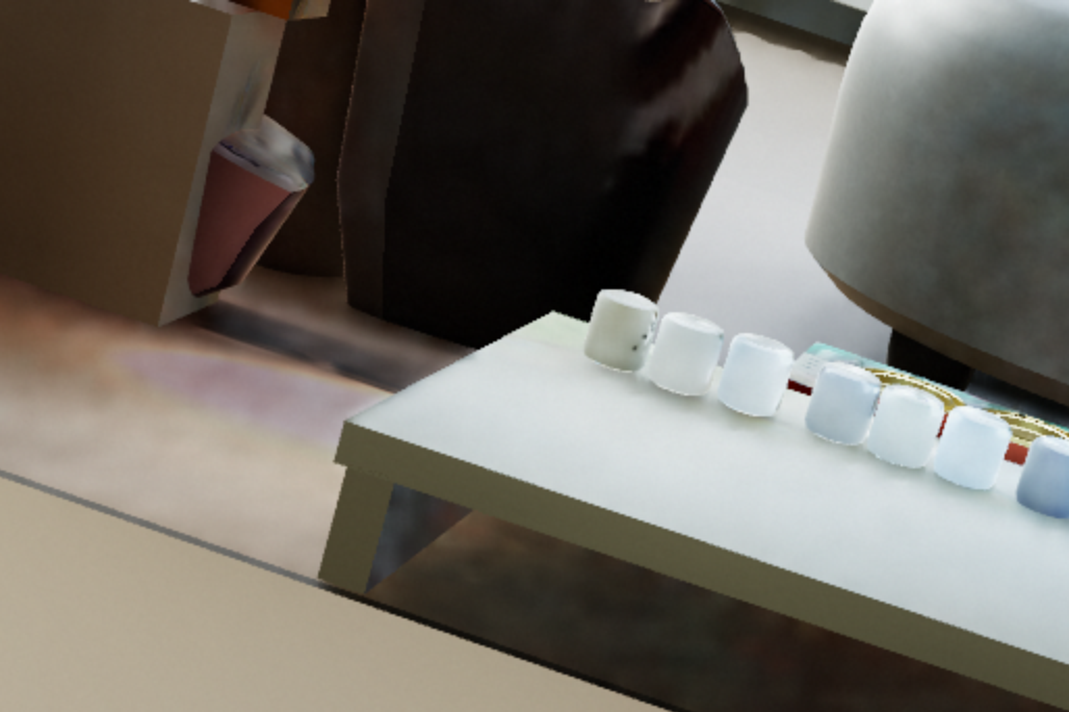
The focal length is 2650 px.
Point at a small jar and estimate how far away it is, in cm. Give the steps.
Pixel: (903, 429)
Opposite edges: (813, 393), (935, 436)
Apparent size = √((935 − 813)² + (436 − 393)²) = 129 px
Physical size ≈ 5.5 cm
Distance from the camera = focal length × physical size ÷ apparent size = 2650 × 5.5 ÷ 129 = 113.0 cm
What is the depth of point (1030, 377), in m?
1.430
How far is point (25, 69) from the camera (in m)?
1.166
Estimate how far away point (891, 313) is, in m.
1.469
